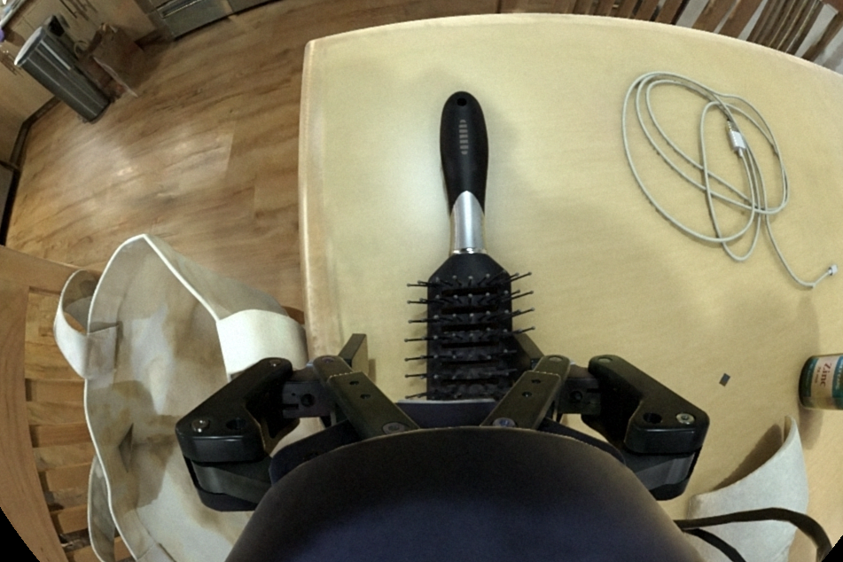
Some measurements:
Which lies nearer to the arm's fingertips, the black hair brush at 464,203 or the white charging cable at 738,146?
The black hair brush.
hand lined up w/ point 440,215 to within 1.1in? Reply YES or NO.
NO.
Which direction and how far sideways to align the fingertips with point 104,300? [inches]
Left by 9.9in.
how far to strafe and how far to raise or lower to aim at point 502,195
[inches]
Right by 1.5in, then up by 3.2in.
how far in front of the tool tip is point 104,300, along the approach
[inches]
Roughly 0.3in.
depth from camera for point 440,215
[inches]
Roughly 8.2in.
Distance the end effector must still advance to come level with point 502,195? [inches]
Roughly 1.6in.
